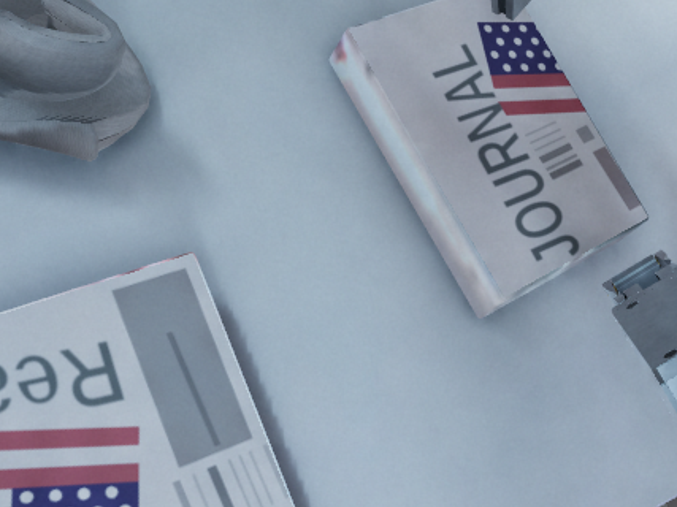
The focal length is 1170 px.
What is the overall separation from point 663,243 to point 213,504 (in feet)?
1.071

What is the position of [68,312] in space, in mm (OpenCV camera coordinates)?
(-117, 26, 540)

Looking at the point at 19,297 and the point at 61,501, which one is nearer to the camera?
the point at 61,501

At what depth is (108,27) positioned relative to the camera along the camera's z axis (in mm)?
558

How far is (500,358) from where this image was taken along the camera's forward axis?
635 millimetres

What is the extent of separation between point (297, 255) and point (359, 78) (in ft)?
0.350

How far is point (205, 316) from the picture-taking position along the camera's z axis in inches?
21.96

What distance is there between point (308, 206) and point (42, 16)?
0.159m

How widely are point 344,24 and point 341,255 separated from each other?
0.145 m

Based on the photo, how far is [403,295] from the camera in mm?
631

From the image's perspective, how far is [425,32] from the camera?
657mm

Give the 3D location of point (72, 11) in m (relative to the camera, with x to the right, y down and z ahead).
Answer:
(-0.117, -0.108, 0.548)

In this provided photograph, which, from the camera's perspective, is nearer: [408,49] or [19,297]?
[19,297]

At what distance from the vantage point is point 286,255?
0.619m

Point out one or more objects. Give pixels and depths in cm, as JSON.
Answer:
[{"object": "grey cloth", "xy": [16, 46], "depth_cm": 54.1}, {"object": "white printed book", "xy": [492, 154], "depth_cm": 64.1}]

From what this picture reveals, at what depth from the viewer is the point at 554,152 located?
65.4cm

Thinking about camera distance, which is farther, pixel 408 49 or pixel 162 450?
pixel 408 49

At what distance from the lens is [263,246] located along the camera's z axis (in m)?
0.617
